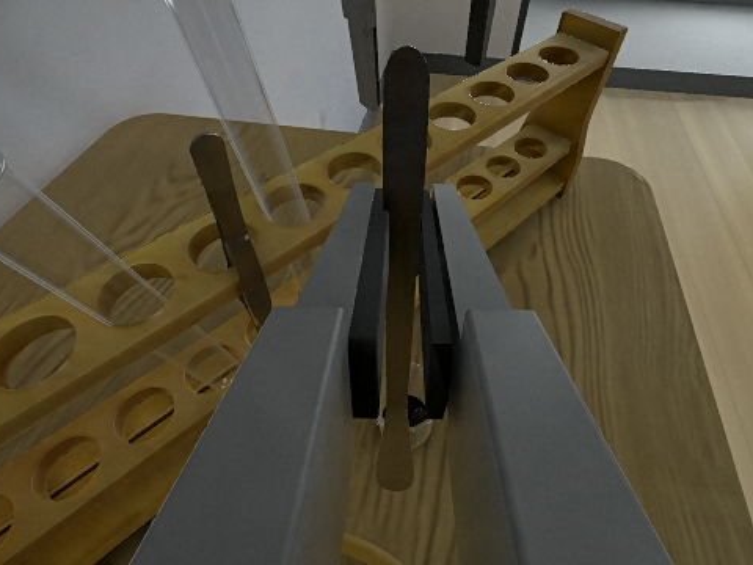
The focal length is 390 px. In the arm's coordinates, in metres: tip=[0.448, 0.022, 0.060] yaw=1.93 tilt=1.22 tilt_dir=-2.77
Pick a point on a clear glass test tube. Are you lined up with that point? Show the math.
Clear glass test tube: at (19, 215)
Where the gripper would land if lowered straight down: (405, 428)
Gap right in the picture ≈ -0.095 m
Gap up in the picture ≈ 0.011 m
Picture right, in the arm's axes = (cos(yaw), sin(yaw)) = (cos(1.93), sin(1.93)) = (-0.352, 0.936)
Picture up, in the arm's axes = (-sin(yaw), cos(yaw)) = (-0.936, -0.352)
Move = gap right × picture right + gap up × picture up = -0.095 × (-0.352, 0.936) + 0.011 × (-0.936, -0.352) = (0.023, -0.093) m
Goal = tip + move = (0.448, 0.022) + (0.023, -0.093) = (0.471, -0.071) m
Length of the move = √(0.023² + (-0.093)²) = 0.096 m
Lined up (within 0.02 m)? 0.096 ≥ 0.02, so no
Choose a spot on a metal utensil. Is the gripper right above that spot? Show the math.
Metal utensil: at (210, 170)
Where the gripper would land if lowered straight down: (405, 428)
Gap right in the picture ≈ -0.060 m
Gap up in the picture ≈ 0.040 m
Picture right, in the arm's axes = (cos(yaw), sin(yaw)) = (cos(1.93), sin(1.93)) = (-0.352, 0.936)
Picture up, in the arm's axes = (-sin(yaw), cos(yaw)) = (-0.936, -0.352)
Move = gap right × picture right + gap up × picture up = -0.060 × (-0.352, 0.936) + 0.040 × (-0.936, -0.352) = (-0.016, -0.070) m
Goal = tip + move = (0.448, 0.022) + (-0.016, -0.070) = (0.432, -0.048) m
Length of the move = √((-0.016)² + (-0.070)²) = 0.072 m
Lined up (within 0.02 m)? 0.072 ≥ 0.02, so no
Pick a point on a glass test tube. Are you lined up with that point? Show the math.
Glass test tube: at (251, 107)
Where the gripper would land if lowered straight down: (405, 428)
Gap right in the picture ≈ -0.053 m
Gap up in the picture ≈ 0.071 m
Picture right, in the arm's axes = (cos(yaw), sin(yaw)) = (cos(1.93), sin(1.93)) = (-0.352, 0.936)
Picture up, in the arm's axes = (-sin(yaw), cos(yaw)) = (-0.936, -0.352)
Move = gap right × picture right + gap up × picture up = -0.053 × (-0.352, 0.936) + 0.071 × (-0.936, -0.352) = (-0.048, -0.075) m
Goal = tip + move = (0.448, 0.022) + (-0.048, -0.075) = (0.400, -0.053) m
Length of the move = √((-0.048)² + (-0.075)²) = 0.089 m
Lined up (within 0.02 m)? 0.089 ≥ 0.02, so no
